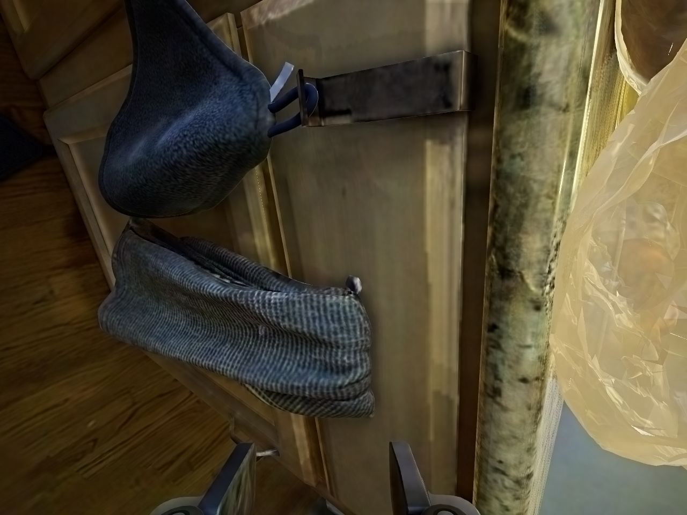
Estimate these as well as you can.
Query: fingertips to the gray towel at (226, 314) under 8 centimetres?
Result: no
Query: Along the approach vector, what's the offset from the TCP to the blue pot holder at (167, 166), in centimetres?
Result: Approx. 9.6 centimetres.
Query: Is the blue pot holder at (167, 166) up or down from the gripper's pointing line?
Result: It's up in the gripper's frame.
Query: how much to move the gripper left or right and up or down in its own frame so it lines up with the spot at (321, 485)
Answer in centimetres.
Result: Go 2.0 centimetres left and 17.7 centimetres down.
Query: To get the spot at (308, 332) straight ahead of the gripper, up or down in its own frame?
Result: It's up.
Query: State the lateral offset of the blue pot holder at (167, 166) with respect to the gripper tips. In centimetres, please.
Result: 11.7 centimetres left, roughly.
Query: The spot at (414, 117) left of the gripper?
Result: no
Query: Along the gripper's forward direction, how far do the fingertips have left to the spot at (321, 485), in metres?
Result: Approx. 0.301 metres.
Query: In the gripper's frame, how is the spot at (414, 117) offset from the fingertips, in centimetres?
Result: The gripper should go 4.2 centimetres right, 15.0 centimetres up and 2.7 centimetres forward.
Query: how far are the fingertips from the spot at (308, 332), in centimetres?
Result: That's about 9.8 centimetres.
